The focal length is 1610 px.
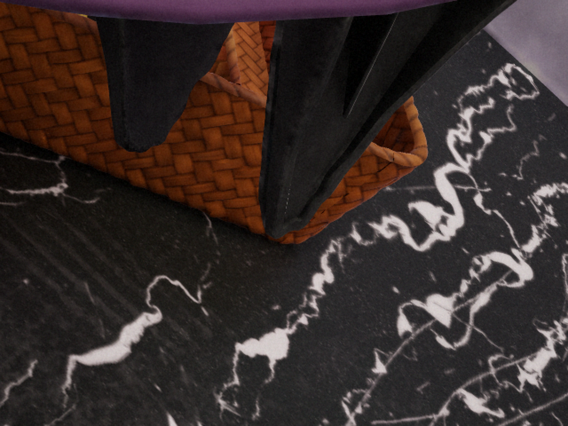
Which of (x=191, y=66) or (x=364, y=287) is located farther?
(x=364, y=287)

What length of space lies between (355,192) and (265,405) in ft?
0.303

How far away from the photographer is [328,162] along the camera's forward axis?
414mm

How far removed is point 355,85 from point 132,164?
195 mm

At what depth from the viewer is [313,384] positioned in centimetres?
57.9

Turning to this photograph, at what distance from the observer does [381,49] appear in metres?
0.408

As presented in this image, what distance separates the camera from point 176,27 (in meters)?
0.449

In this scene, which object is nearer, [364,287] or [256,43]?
[364,287]

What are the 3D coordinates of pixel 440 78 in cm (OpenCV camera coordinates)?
(7.9, -6.8, 80.8)

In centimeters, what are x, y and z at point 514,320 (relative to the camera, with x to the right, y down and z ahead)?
(9.9, 4.6, 69.2)

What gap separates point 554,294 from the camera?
72.9 centimetres

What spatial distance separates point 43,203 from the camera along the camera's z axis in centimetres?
55.7

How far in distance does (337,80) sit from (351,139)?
2.1 cm

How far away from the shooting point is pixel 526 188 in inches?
30.83

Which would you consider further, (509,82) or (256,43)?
(509,82)

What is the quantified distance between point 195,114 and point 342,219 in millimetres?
122

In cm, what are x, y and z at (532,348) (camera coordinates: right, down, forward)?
(10.6, 5.8, 68.6)

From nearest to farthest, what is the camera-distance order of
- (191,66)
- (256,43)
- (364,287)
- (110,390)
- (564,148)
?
(191,66) < (110,390) < (364,287) < (256,43) < (564,148)

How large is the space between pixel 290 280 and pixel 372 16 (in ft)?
0.774

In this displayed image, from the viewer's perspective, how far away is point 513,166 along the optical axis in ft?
2.594

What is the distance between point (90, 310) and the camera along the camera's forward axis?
53.4cm

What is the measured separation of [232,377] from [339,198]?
88 millimetres

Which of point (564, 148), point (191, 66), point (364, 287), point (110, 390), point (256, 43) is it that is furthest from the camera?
point (564, 148)
